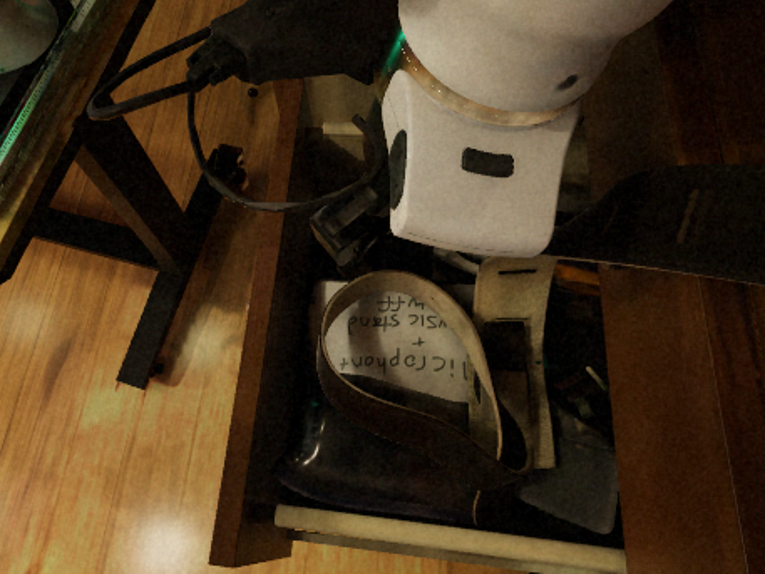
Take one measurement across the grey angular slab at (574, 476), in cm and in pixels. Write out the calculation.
True size ~ 5.9 cm
Edges: (559, 518), (592, 430)
Size in pixels = sqrt((592 - 559)**2 + (518 - 430)**2) = 94 px
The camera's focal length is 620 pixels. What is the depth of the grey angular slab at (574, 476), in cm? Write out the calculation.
Depth = focal length * true size / size in pixels = 620 * 5.9 / 94 = 38.9 cm
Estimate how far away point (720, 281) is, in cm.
25.9
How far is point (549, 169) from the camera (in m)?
0.248
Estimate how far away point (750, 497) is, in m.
0.224
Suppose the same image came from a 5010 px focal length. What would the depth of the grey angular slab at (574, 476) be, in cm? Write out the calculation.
Depth = focal length * true size / size in pixels = 5010 * 5.9 / 94 = 314.5 cm
